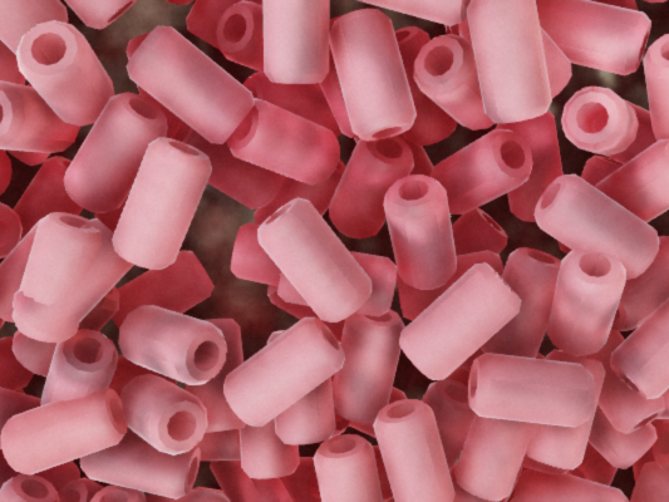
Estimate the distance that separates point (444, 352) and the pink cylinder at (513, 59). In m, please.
0.025 m

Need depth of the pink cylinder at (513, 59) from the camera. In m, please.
0.073 m

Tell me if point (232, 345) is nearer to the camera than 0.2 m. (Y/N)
Y

